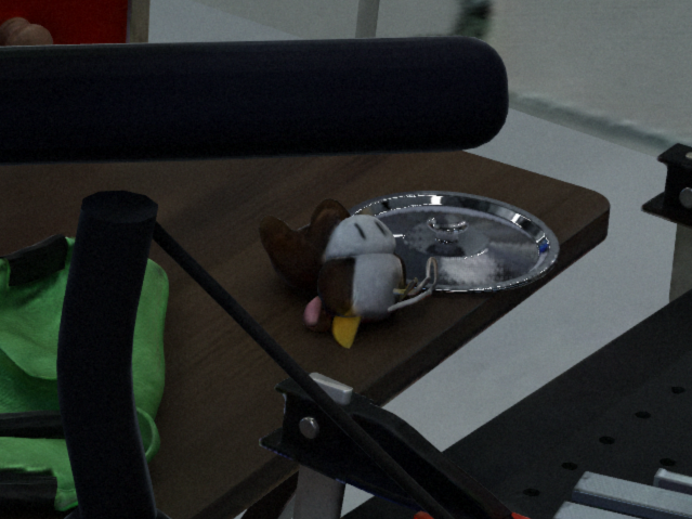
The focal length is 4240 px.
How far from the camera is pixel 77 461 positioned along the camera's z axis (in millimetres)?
1095

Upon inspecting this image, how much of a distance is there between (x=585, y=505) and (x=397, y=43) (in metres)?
0.354

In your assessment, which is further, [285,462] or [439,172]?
[439,172]

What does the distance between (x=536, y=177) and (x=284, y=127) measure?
2.733ft

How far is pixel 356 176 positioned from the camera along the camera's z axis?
74.49 inches

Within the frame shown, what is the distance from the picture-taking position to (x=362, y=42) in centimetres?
109.1

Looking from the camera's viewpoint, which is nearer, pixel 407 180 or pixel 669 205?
pixel 669 205

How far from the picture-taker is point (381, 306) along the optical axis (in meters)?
1.753

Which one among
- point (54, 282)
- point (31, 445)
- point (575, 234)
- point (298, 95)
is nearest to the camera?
point (298, 95)

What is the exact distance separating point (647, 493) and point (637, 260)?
81.81 inches

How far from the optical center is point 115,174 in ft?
6.156

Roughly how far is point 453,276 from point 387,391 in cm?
9.4

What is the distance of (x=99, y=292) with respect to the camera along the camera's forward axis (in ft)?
3.527

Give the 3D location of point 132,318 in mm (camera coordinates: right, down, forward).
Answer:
(-55, 15, 1084)

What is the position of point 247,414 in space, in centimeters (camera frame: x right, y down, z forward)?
(-3.9, 6.2, 168.5)

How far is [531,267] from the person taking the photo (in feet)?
5.971

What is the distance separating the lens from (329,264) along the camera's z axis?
5.756 feet

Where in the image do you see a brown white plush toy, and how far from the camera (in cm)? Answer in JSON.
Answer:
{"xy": [348, 249], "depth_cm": 175.2}
